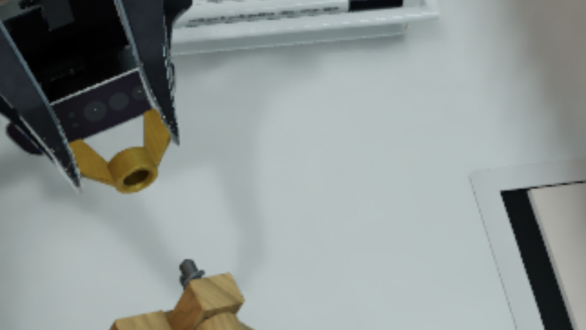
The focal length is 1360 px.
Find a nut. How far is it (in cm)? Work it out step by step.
Position in the image: (136, 174)
Endpoints: (81, 176), (170, 140)
Apparent size = sqrt((170 - 81)^2 + (176 - 140)^2) = 96 px
True size ≈ 3.3 cm
Distance from the camera = focal length * true size / apparent size = 1360 * 3.3 / 96 = 46.8 cm
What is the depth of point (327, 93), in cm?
71.6
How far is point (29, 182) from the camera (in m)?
0.669
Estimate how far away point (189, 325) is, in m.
0.441
